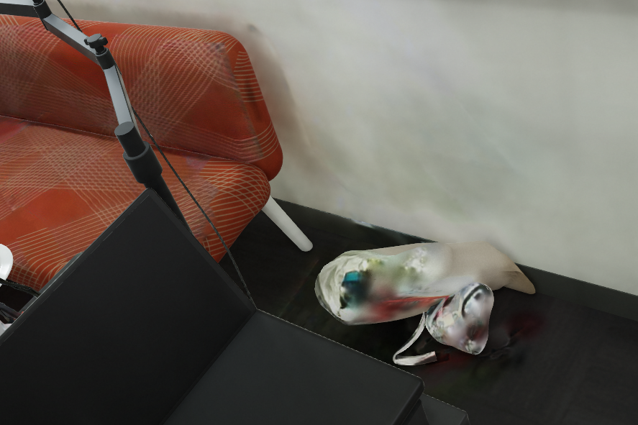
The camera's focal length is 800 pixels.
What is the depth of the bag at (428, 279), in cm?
209.2
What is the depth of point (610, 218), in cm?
177.5
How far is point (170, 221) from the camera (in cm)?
105.6
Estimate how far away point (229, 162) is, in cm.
216.1
